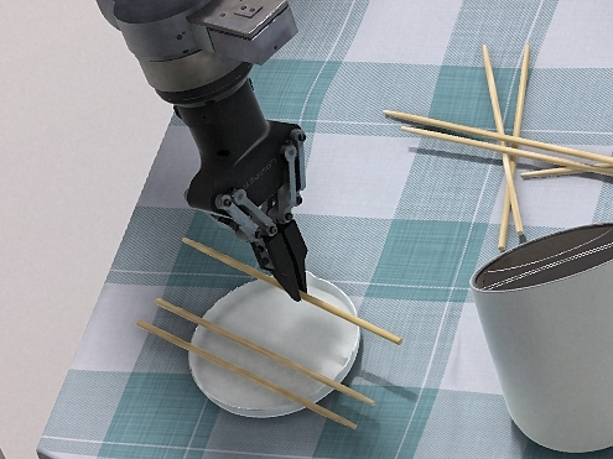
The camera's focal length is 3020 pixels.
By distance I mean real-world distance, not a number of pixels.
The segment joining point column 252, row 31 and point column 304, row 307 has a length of 1.0ft.
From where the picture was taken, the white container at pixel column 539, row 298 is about 6.1ft away.
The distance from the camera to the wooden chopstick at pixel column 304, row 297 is 6.8ft.
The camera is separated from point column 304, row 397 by 6.8ft.
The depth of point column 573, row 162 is 7.0ft.
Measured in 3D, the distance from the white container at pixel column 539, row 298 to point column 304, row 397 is 0.9ft.
